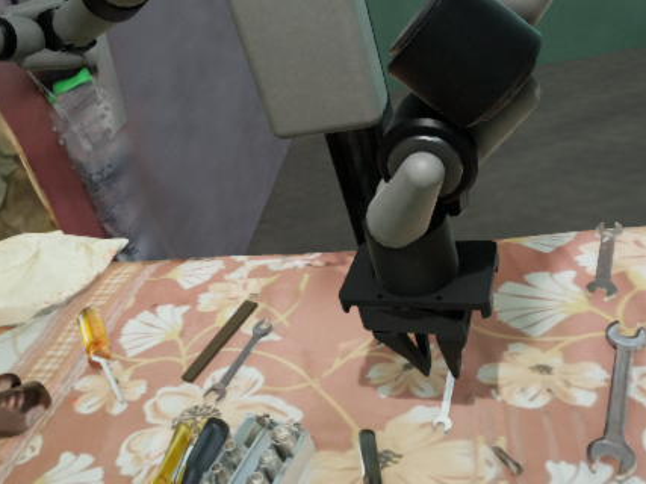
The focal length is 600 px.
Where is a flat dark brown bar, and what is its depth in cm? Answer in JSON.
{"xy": [229, 328], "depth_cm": 61.3}
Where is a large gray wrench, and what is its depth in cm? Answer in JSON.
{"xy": [614, 415], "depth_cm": 41.1}
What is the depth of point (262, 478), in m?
0.423
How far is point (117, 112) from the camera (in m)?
1.541
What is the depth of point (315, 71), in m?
0.811
